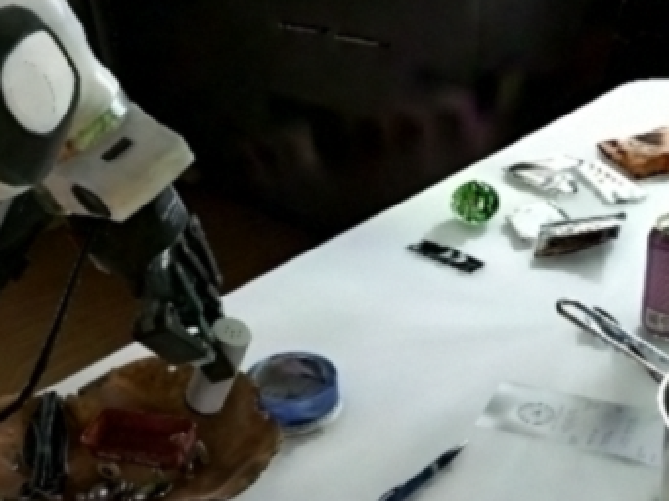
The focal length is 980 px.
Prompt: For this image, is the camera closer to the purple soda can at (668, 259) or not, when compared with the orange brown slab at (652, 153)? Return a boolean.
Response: True

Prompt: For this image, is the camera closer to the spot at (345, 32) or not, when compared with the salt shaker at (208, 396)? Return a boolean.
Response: False

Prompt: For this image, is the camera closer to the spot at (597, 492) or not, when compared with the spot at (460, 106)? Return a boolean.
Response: True

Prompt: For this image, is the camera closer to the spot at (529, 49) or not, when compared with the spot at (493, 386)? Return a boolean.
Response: False

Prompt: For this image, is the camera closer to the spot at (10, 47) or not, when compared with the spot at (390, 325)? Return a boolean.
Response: True

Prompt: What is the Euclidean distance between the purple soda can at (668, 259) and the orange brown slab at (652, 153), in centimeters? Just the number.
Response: 46.7

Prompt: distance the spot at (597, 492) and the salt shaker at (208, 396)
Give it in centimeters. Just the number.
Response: 34.5

